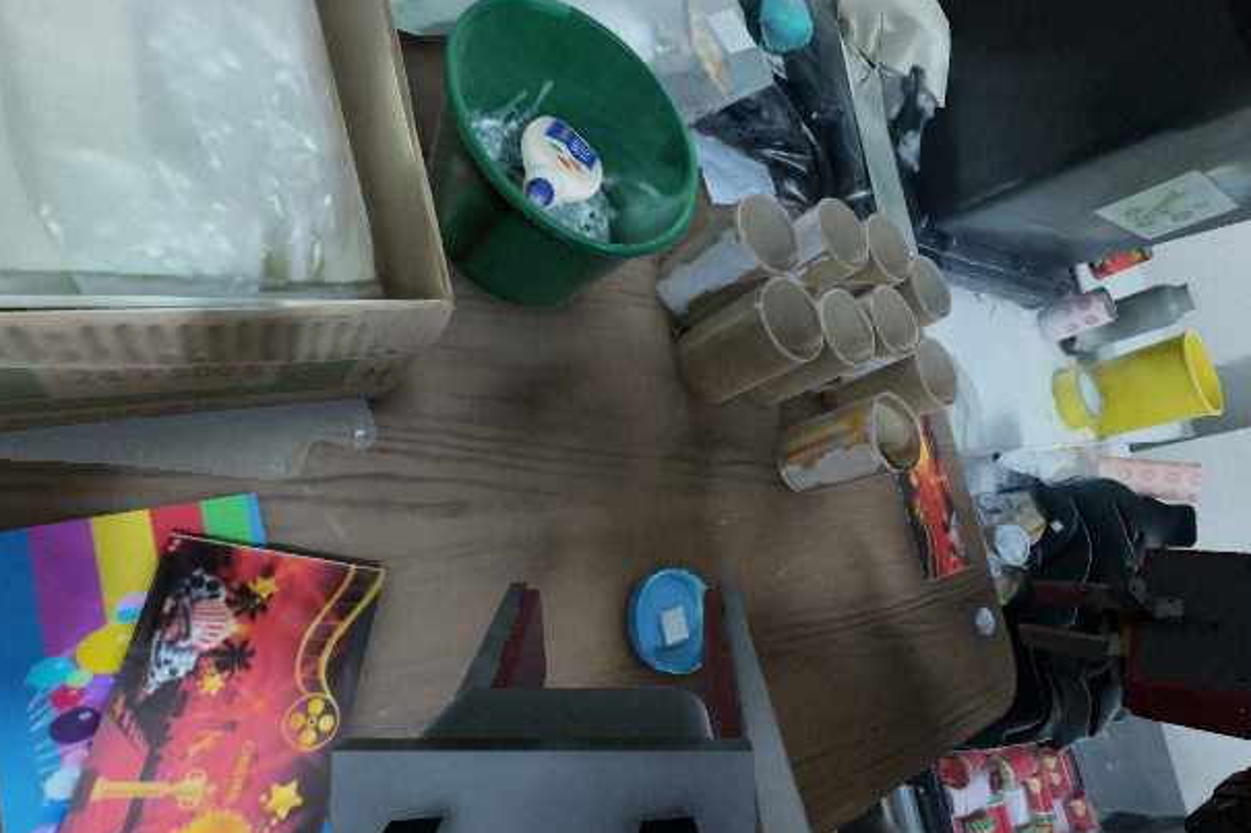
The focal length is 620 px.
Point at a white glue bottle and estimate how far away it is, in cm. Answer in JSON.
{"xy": [548, 141], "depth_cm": 37.0}
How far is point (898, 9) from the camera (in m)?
0.648
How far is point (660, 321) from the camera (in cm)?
48.7
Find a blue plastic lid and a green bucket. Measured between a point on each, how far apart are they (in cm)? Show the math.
Blue plastic lid: at (681, 590), depth: about 43.4 cm
Green bucket: at (611, 98), depth: about 40.5 cm
Gap in the image plane: about 32.9 cm
Depth gap = 43.4 - 40.5 = 2.9 cm
Distance = sqrt(gap in the image plane^2 + depth gap^2) = sqrt(32.9^2 + 2.9^2) = 33.0 cm
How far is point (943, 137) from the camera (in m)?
0.742
